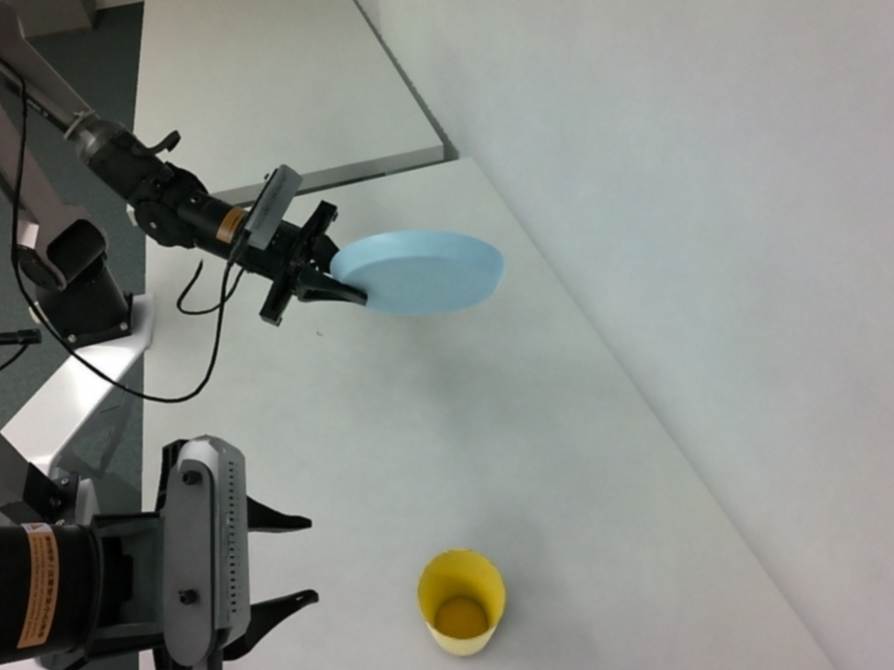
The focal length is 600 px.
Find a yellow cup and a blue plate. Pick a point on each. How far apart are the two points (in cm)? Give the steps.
Yellow cup: at (465, 624), depth ≈ 56.9 cm
Blue plate: at (402, 289), depth ≈ 62.5 cm
Gap across the image ≈ 32.8 cm
Depth gap = 62.5 - 56.9 = 5.6 cm
Total distance = √(gap across the image² + depth gap²) = √(32.8² + 5.6²) = 33.3 cm
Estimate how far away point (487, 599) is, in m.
0.562
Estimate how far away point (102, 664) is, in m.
0.777
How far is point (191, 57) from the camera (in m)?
1.537
